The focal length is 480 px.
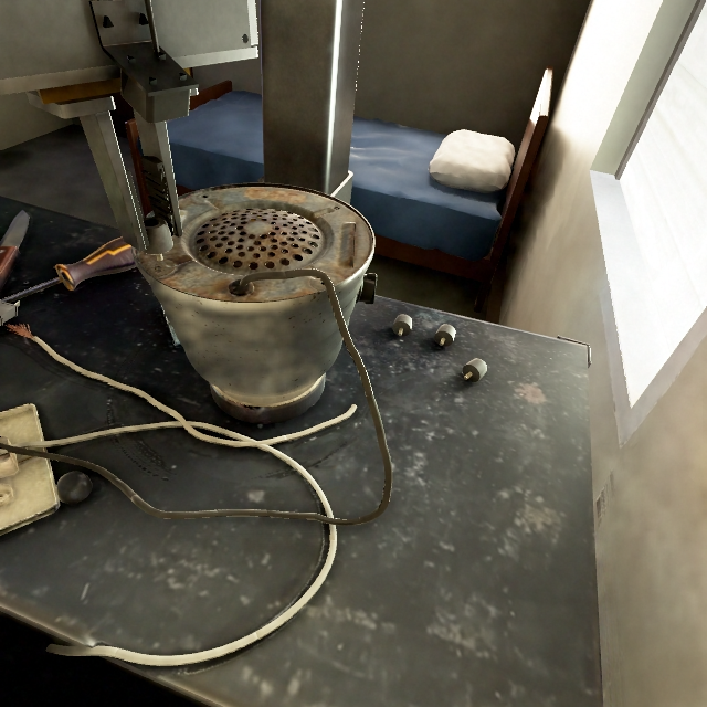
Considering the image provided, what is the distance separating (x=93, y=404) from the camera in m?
0.44

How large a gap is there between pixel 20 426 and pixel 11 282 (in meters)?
0.24

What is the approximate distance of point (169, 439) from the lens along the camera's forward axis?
0.42m

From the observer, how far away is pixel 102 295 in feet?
1.84

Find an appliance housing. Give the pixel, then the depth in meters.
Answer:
[234,354], 0.349 meters

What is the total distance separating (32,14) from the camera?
0.20m

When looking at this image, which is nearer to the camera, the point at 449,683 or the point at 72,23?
the point at 72,23

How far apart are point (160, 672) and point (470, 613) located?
0.20m

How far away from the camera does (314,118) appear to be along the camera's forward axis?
2.657ft

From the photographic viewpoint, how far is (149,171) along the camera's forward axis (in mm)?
294

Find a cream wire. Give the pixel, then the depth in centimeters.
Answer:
(182, 421), 42.6 centimeters

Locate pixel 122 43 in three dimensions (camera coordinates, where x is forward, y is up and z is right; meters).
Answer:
(0.228, 0.146, -0.109)

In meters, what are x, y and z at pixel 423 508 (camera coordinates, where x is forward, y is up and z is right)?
(0.386, -0.124, 0.056)

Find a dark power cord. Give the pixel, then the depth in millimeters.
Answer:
[333,302], 316 millimeters

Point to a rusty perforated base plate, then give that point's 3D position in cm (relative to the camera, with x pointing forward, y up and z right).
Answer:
(178, 273), at (32.6, 5.4, -11.8)

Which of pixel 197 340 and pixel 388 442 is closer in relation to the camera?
pixel 197 340

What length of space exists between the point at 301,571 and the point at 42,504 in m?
0.20

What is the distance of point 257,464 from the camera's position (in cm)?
40.8

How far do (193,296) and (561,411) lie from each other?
1.177 feet

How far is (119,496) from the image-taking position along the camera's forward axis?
0.38 meters

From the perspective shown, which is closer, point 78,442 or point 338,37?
point 78,442
